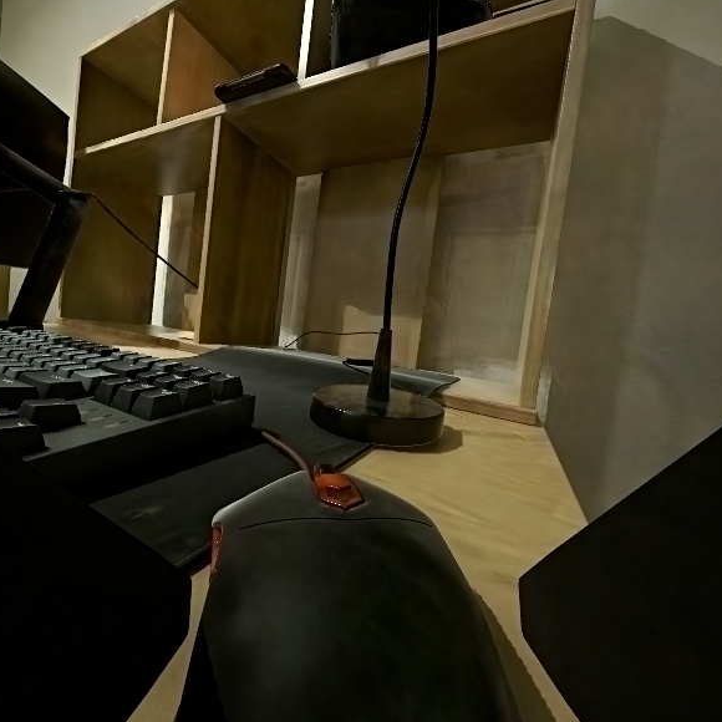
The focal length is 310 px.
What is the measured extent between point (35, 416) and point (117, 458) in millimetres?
37

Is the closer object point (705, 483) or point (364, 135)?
point (705, 483)

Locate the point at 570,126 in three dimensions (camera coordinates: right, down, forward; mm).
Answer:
(234, -262, 326)

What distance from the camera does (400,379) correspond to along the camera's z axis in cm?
42.3

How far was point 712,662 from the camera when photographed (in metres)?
0.034

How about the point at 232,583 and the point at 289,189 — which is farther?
the point at 289,189

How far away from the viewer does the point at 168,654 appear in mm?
64

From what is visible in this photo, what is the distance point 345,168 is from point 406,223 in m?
0.222

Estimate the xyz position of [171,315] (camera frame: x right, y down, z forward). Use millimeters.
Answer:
(-690, -171, 1104)

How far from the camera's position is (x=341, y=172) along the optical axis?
716 mm

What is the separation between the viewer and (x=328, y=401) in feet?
0.814

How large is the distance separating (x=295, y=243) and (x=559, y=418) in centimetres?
77.0

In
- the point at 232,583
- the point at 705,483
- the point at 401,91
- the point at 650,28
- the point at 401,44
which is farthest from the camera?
the point at 650,28

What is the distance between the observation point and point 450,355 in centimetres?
68.2

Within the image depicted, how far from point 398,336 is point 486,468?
46.8 cm

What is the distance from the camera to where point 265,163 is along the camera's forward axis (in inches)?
27.11

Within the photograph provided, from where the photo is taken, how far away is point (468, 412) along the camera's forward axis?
1.250 feet
